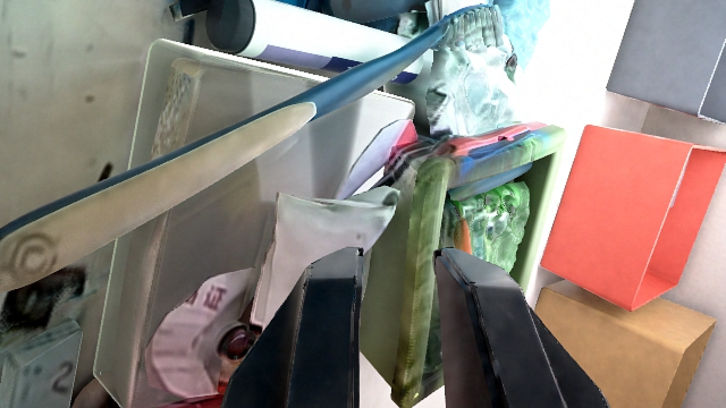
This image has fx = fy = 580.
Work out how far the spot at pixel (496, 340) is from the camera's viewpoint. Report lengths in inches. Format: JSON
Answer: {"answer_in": 2.6}
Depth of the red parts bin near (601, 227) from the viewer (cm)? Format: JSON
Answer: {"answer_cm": 42.0}
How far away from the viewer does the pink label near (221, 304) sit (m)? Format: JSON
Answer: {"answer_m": 0.186}
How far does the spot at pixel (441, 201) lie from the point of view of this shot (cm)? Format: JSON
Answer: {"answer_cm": 20.3}
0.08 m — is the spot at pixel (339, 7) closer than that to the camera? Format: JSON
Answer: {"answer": false}
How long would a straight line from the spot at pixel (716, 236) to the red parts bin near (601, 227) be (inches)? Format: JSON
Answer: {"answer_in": 5.8}
